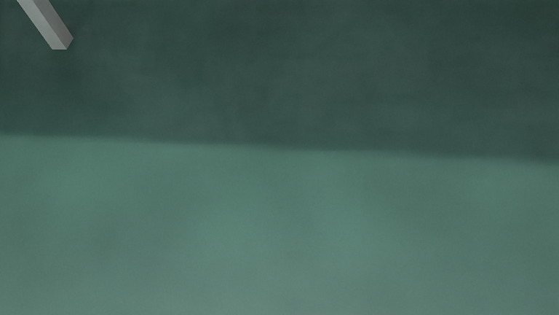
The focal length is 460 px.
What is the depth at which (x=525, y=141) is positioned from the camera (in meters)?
0.752

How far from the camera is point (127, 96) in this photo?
0.959 metres

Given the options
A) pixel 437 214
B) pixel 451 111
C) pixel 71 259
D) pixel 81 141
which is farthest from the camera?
pixel 81 141

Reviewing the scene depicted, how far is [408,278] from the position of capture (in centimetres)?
65.5

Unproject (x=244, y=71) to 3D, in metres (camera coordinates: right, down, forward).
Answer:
(-0.071, -0.176, 0.948)

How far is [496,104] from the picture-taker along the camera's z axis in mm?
803

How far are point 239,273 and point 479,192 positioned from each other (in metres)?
0.386

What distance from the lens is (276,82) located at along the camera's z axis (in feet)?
3.006

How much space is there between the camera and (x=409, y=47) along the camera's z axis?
91.4 centimetres

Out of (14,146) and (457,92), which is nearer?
(457,92)

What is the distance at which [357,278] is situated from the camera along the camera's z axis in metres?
0.666

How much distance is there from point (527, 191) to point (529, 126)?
0.127 m

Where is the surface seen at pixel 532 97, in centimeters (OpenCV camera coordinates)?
(43.6, -10.4, 80.0)

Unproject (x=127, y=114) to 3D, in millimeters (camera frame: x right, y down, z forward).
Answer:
(-304, -87, 929)

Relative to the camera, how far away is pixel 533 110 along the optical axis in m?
0.784

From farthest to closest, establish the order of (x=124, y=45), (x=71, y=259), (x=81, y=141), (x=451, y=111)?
1. (x=124, y=45)
2. (x=81, y=141)
3. (x=451, y=111)
4. (x=71, y=259)

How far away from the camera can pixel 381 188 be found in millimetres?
744

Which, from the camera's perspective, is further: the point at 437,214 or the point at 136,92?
the point at 136,92

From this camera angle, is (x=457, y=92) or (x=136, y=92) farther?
(x=136, y=92)

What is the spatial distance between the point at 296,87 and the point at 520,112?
395 millimetres

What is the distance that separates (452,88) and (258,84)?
364mm

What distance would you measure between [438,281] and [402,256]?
0.059 m

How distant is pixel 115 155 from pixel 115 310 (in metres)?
0.299
